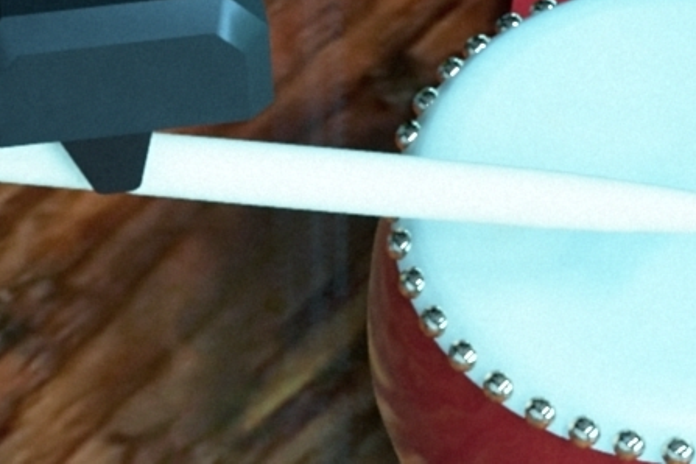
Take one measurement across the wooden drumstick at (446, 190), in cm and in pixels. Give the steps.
Real size ≈ 1.5 cm
Edge pixels: (444, 220), (449, 159)
Size in the image = √((449 − 444)² + (220 − 159)²) = 61 px
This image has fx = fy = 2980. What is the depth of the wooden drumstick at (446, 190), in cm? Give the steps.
Depth = focal length × real size / size in the image = 2980 × 1.5 / 61 = 73.3 cm
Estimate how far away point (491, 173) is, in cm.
72.7
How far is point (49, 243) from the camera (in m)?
0.947
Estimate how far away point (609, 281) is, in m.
0.784
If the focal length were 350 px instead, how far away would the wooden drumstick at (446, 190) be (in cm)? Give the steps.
Depth = focal length × real size / size in the image = 350 × 1.5 / 61 = 8.6 cm
